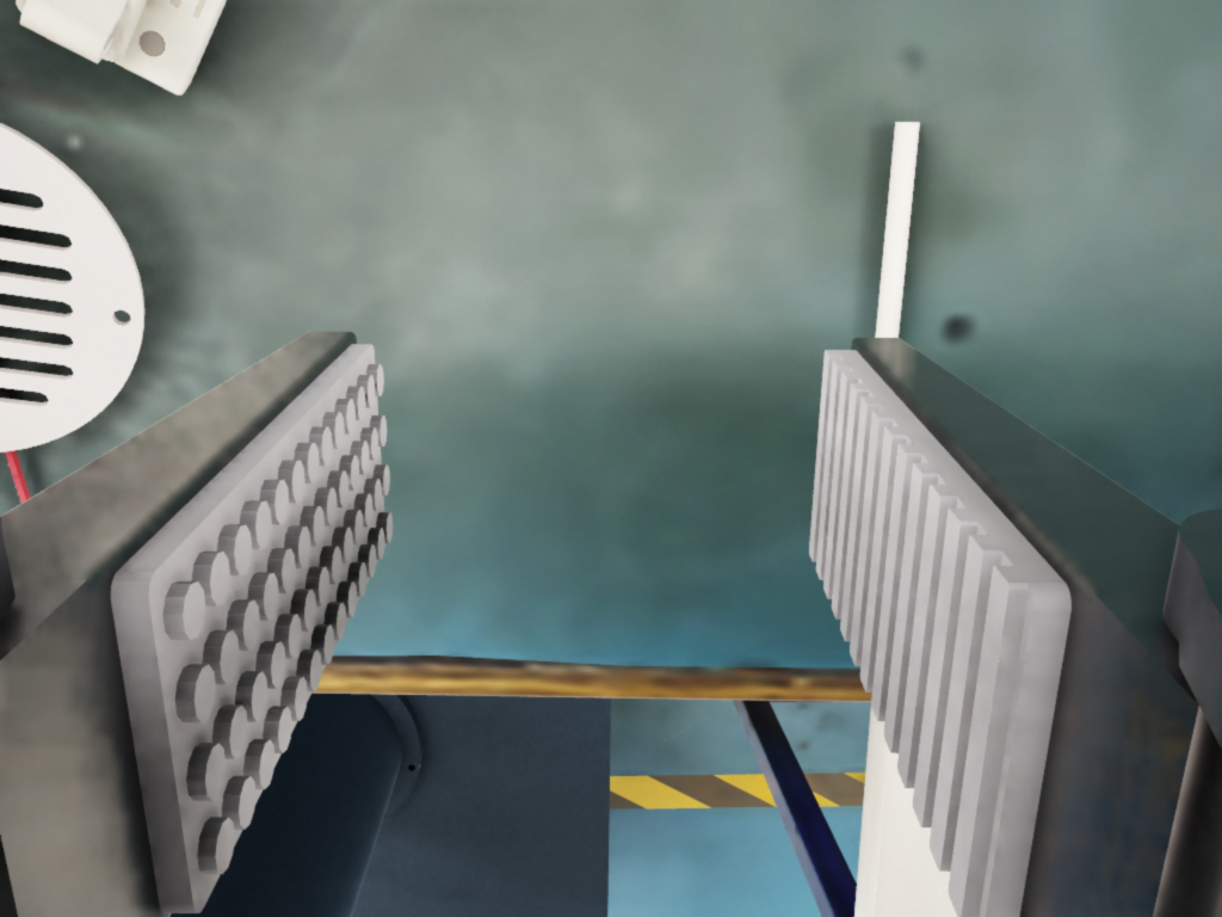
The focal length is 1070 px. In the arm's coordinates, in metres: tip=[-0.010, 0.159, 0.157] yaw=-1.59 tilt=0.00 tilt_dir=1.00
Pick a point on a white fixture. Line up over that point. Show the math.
White fixture: pixel (90, 359)
Going straight down, the gripper lands at: (613, 245)
Error right in the picture ≈ -0.121 m
Error up in the picture ≈ -0.025 m
Picture right, in the arm's axes = (cos(yaw), sin(yaw)) = (cos(-1.59), sin(-1.59)) = (-0.019, -1.000)
Picture up, in the arm's axes = (-sin(yaw), cos(yaw)) = (1.000, -0.019)
Move = error right × picture right + error up × picture up = -0.121 × (-0.019, -1.000) + (-0.025) × (1.000, -0.019) = (-0.023, 0.121) m
Goal = tip + move = (-0.010, 0.159) + (-0.023, 0.121) = (-0.033, 0.280) m
Length of the move = √((-0.023)² + 0.121²) = 0.123 m
Lined up to begin with (within 0.02 m)? 0.123 ≥ 0.02, so no
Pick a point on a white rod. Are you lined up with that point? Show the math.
White rod: pixel (890, 309)
Going straight down, the gripper lands at: (613, 245)
Error right in the picture ≈ 0.064 m
Error up in the picture ≈ -0.014 m
Picture right, in the arm's axes = (cos(yaw), sin(yaw)) = (cos(-1.59), sin(-1.59)) = (-0.019, -1.000)
Picture up, in the arm's axes = (-sin(yaw), cos(yaw)) = (1.000, -0.019)
Move = error right × picture right + error up × picture up = 0.064 × (-0.019, -1.000) + (-0.014) × (1.000, -0.019) = (-0.015, -0.064) m
Goal = tip + move = (-0.010, 0.159) + (-0.015, -0.064) = (-0.025, 0.095) m
Length of the move = √((-0.015)² + (-0.064)²) = 0.066 m
Lined up (within 0.02 m)? 0.066 ≥ 0.02, so no
